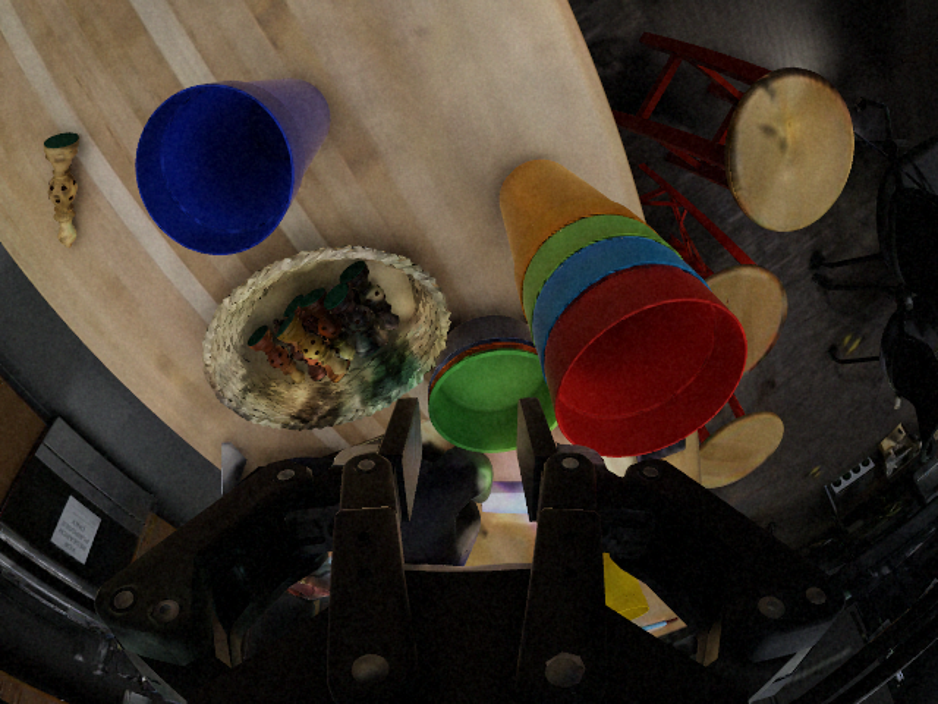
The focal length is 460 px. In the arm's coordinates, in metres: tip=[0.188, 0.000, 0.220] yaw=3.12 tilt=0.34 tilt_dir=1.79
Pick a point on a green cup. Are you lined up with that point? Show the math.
Green cup: pixel (543, 258)
Where the gripper would land: (442, 184)
Gap right in the image ≈ 0.043 m
Gap up in the image ≈ 0.013 m (as if seen from straight overhead; perspective puts the point's pixel below the landing spot)
Image right, in the arm's axes = (cos(yaw), sin(yaw)) = (cos(3.12), sin(3.12)) = (-1.000, 0.022)
Image up, in the arm's axes = (-sin(yaw), cos(yaw)) = (-0.022, -1.000)
Move = gap right * image right + gap up * image up = 0.043 * (-1.000, 0.022) + 0.013 * (-0.022, -1.000) = (-0.043, -0.012) m
Goal = tip + move = (0.188, 0.000) + (-0.043, -0.012) = (0.145, -0.012) m
Length of the move = sqrt((-0.043)^2 + (-0.012)^2) = 0.045 m
Lined up (within 0.02 m)? 0.045 >= 0.02, so no
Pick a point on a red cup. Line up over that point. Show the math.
Red cup: pixel (608, 395)
Where the gripper would land: (442, 184)
Gap right in the image ≈ 0.078 m
Gap up in the image ≈ -0.048 m
Image right, in the arm's axes = (cos(yaw), sin(yaw)) = (cos(3.12), sin(3.12)) = (-1.000, 0.022)
Image up, in the arm's axes = (-sin(yaw), cos(yaw)) = (-0.022, -1.000)
Move = gap right * image right + gap up * image up = 0.078 * (-1.000, 0.022) + (-0.048) * (-0.022, -1.000) = (-0.077, 0.050) m
Goal = tip + move = (0.188, 0.000) + (-0.077, 0.050) = (0.111, 0.050) m
Length of the move = sqrt((-0.077)^2 + 0.050^2) = 0.092 m
Lined up already (within 0.02 m)? 0.092 >= 0.02, so no
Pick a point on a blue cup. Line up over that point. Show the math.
Blue cup: pixel (632, 253)
Where the gripper would land: (442, 184)
Gap right in the image ≈ 0.072 m
Gap up in the image ≈ 0.034 m (as if seen from straight overhead; perspective puts the point's pixel below the landing spot)
Image right, in the arm's axes = (cos(yaw), sin(yaw)) = (cos(3.12), sin(3.12)) = (-1.000, 0.022)
Image up, in the arm's axes = (-sin(yaw), cos(yaw)) = (-0.022, -1.000)
Move = gap right * image right + gap up * image up = 0.072 * (-1.000, 0.022) + 0.034 * (-0.022, -1.000) = (-0.073, -0.032) m
Goal = tip + move = (0.188, 0.000) + (-0.073, -0.032) = (0.115, -0.032) m
Length of the move = sqrt((-0.073)^2 + (-0.032)^2) = 0.080 m
Lined up already (within 0.02 m)? 0.080 >= 0.02, so no
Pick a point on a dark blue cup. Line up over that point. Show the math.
Dark blue cup: pixel (251, 159)
Where the gripper would land: (442, 184)
Gap right in the image ≈ -0.142 m
Gap up in the image ≈ 0.042 m
Image right, in the arm's axes = (cos(yaw), sin(yaw)) = (cos(3.12), sin(3.12)) = (-1.000, 0.022)
Image up, in the arm's axes = (-sin(yaw), cos(yaw)) = (-0.022, -1.000)
Move = gap right * image right + gap up * image up = -0.142 * (-1.000, 0.022) + 0.042 * (-0.022, -1.000) = (0.141, -0.045) m
Goal = tip + move = (0.188, 0.000) + (0.141, -0.045) = (0.329, -0.045) m
Length of the move = sqrt(0.141^2 + (-0.045)^2) = 0.148 m
Lined up already (within 0.02 m)? 0.148 >= 0.02, so no
